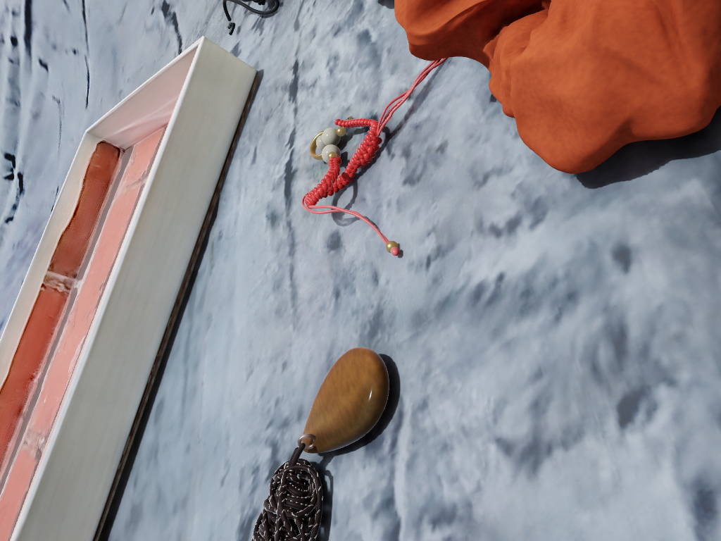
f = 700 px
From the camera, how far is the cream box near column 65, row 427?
about 31.4 cm
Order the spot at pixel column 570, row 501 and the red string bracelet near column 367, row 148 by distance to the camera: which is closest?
the spot at pixel column 570, row 501
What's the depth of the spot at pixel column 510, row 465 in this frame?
about 15.6 cm
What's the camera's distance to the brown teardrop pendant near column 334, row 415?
about 19.9 cm
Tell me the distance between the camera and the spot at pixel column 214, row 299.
about 32.3 cm
